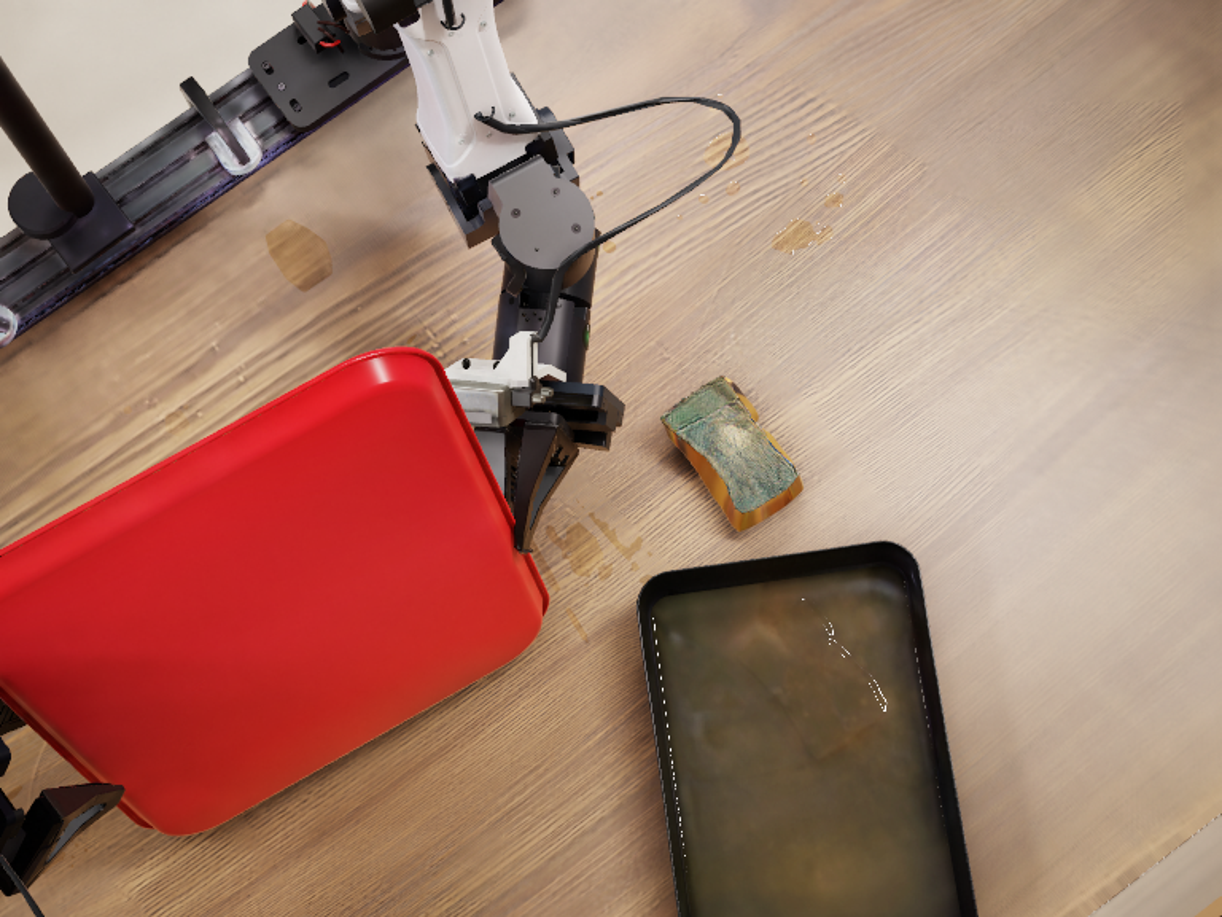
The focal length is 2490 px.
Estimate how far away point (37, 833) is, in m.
1.373
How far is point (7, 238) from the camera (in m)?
1.722
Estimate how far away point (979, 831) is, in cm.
160.2
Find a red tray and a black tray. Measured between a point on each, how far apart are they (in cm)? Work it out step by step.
Red tray: pixel (368, 612), depth ≈ 147.9 cm
Black tray: pixel (791, 701), depth ≈ 162.0 cm
Difference across the image ≈ 26.9 cm
Depth difference = 162.0 - 147.9 = 14.1 cm
Straight-line distance = √(difference across the image² + depth difference²) = √(26.9² + 14.1²) = 30.4 cm
